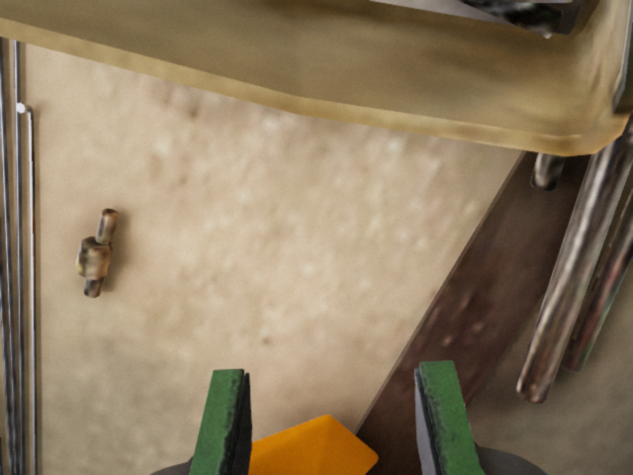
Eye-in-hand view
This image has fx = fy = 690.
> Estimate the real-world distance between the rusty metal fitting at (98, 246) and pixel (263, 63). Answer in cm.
The distance of the rusty metal fitting at (98, 246) from pixel (263, 63) is about 12.2 cm.
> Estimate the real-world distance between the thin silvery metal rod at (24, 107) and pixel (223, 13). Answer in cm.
The distance of the thin silvery metal rod at (24, 107) from pixel (223, 13) is about 9.1 cm.
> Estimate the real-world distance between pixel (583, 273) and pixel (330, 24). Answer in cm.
The distance of pixel (583, 273) from pixel (330, 24) is about 13.3 cm.
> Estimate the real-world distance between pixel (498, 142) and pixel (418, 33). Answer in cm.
The distance of pixel (498, 142) from pixel (418, 33) is about 7.0 cm.
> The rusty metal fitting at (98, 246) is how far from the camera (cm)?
The z-distance from the camera to the rusty metal fitting at (98, 246) is 27.2 cm.
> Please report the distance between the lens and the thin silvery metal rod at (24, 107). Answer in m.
The range from the camera to the thin silvery metal rod at (24, 107) is 0.253 m.
